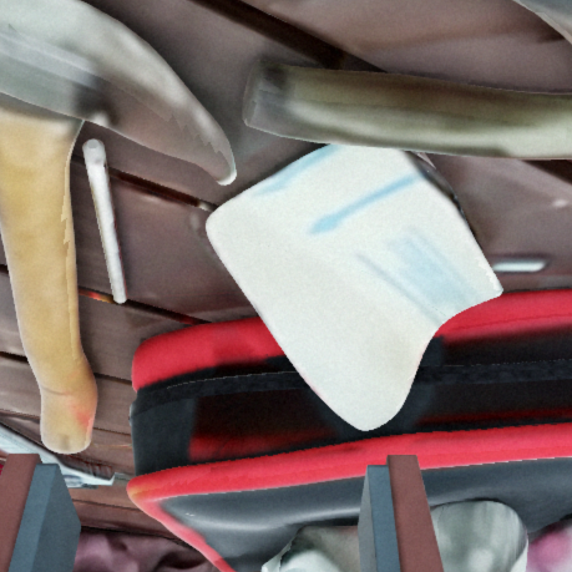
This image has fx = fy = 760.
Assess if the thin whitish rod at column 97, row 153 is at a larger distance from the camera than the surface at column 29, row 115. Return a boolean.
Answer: true
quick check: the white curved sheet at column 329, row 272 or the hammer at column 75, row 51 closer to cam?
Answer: the hammer
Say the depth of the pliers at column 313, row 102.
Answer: around 6.9 in
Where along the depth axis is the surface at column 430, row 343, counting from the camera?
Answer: around 10.9 in
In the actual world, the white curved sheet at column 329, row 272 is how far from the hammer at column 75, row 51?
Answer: around 4.6 in
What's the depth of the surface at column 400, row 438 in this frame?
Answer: around 10.1 in
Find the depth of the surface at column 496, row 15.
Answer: around 6.8 in
